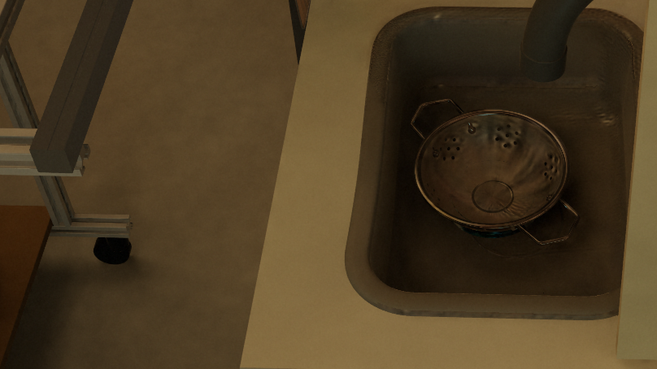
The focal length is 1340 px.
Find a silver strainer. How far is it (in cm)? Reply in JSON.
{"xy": [480, 193], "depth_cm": 88.0}
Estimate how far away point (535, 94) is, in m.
0.94
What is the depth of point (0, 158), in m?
0.77
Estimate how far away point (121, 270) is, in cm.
159.3
